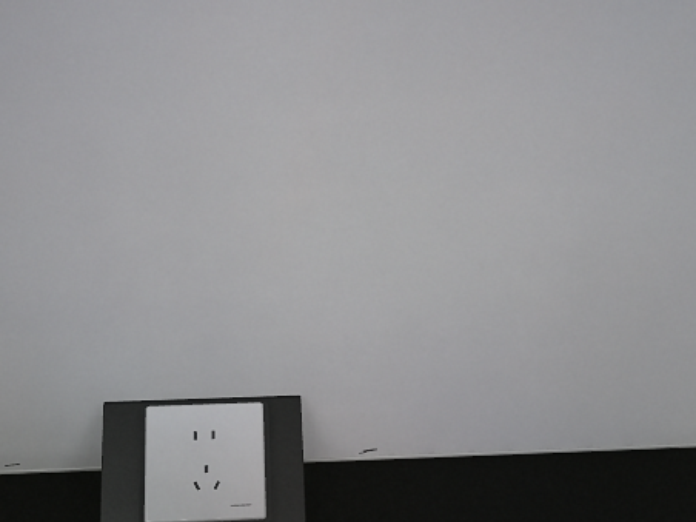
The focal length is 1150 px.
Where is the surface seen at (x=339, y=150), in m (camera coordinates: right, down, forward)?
(-0.006, -0.072, 0.746)

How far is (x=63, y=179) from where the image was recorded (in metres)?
0.741

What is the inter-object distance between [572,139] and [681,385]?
0.250 m

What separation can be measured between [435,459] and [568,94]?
0.325 metres

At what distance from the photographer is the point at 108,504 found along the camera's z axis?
0.817 m

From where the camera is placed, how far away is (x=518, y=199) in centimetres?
78.0

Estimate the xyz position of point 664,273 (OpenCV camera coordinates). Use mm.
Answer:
(228, 9, 827)

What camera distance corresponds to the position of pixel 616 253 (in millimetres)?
813

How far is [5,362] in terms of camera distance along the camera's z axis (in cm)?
82.4

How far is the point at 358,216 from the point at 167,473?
0.233 m

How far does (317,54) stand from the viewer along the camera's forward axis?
70.6cm

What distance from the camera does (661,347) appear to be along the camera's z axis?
868 mm

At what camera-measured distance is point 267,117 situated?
72.8 centimetres

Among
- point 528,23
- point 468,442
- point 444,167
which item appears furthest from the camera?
point 468,442

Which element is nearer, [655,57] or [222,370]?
[655,57]

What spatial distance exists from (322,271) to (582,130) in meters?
0.201

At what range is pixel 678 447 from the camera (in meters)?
0.928

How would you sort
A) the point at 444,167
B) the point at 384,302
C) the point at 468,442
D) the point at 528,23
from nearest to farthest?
the point at 528,23
the point at 444,167
the point at 384,302
the point at 468,442

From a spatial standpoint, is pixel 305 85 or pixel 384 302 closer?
pixel 305 85

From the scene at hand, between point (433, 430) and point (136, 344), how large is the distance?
24.2 centimetres

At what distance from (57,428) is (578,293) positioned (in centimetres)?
40.1

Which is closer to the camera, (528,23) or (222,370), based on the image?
(528,23)

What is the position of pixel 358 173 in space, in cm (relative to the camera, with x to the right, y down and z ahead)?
(0.7, -5.8, 75.7)
